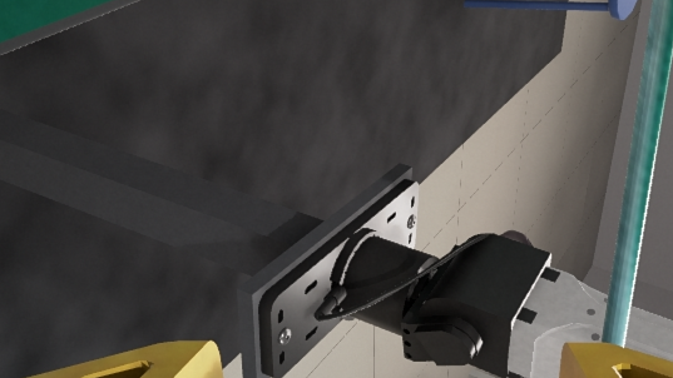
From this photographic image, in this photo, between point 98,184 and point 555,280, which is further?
point 98,184

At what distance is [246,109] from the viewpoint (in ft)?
5.883

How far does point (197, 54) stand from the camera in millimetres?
1621

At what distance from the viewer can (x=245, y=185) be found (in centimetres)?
186.3

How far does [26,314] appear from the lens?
1441 mm

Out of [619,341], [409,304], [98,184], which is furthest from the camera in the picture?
[98,184]

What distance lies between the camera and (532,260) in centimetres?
55.1

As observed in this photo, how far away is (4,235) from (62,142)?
2.183 ft

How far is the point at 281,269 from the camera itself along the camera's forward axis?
1.851 ft

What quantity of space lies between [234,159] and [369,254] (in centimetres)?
123.3

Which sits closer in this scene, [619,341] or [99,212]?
[619,341]

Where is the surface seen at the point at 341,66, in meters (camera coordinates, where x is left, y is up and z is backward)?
(-0.015, 0.289, -2.068)

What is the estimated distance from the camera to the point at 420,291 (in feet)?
1.911

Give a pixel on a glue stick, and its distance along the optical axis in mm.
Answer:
(638, 154), 231 mm

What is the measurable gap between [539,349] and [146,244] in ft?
4.006

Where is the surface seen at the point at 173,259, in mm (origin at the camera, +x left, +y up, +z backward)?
(317, -142, -1725)

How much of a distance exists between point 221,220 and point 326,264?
0.105 metres

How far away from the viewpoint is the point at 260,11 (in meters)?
1.744
